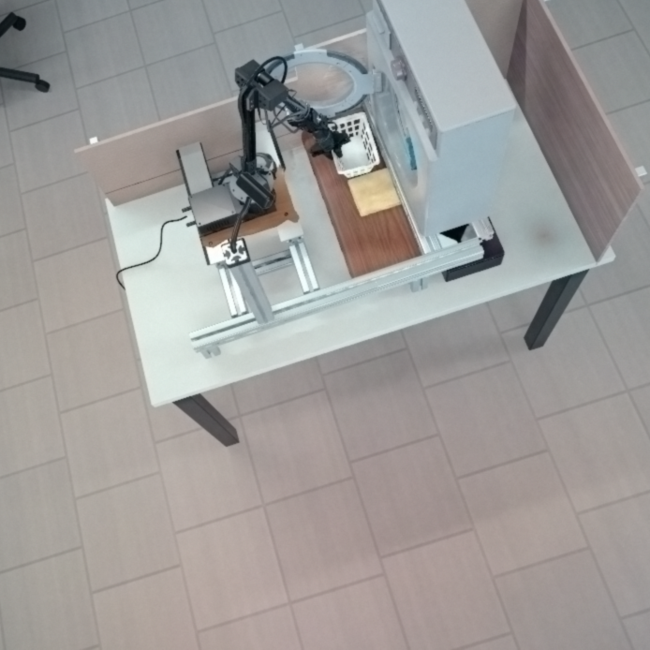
Input: What gripper opening do I need for the yellow folded cloth at (380, 193)?
[A] 0.06 metres
[B] 0.10 metres
Output: [B]
Input: Could you estimate how far the washing machine at (437, 112) is from the camera?
[A] 2.14 metres
[B] 1.40 metres
[C] 3.29 metres
Output: [B]
Input: If I drew a straight line from the yellow folded cloth at (380, 193) to the washing machine at (437, 112), how long would it be?
[A] 0.50 metres
[B] 0.27 metres
Output: [A]
